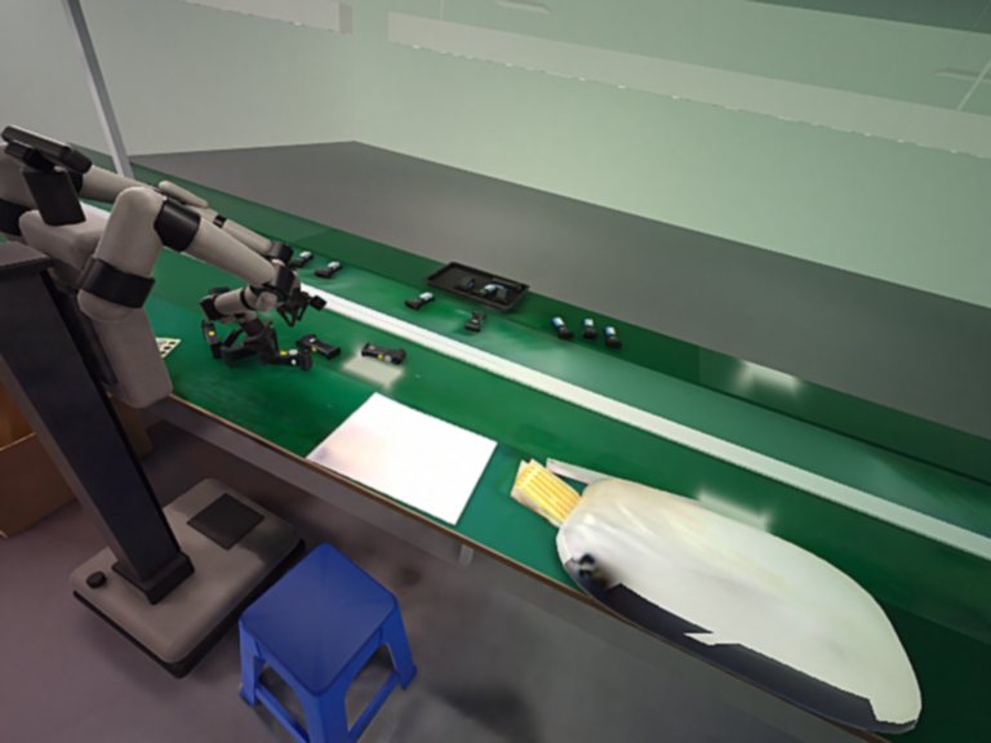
- Tell me the distance between the camera and the blue stool located at (338,637). (in cm) A rough figure will do. Answer in a sentence.
- I'd estimate 100 centimetres.
- Edge to edge, how wide is the white sheet located at (407,446), in cm? A rough figure will do. Tell me briefly.
- Approximately 44 centimetres.
- Of the two, the white sheet located at (407,446) and the black tray located at (447,276), which is closest to the camera? Tell me briefly.
- Going with the white sheet.
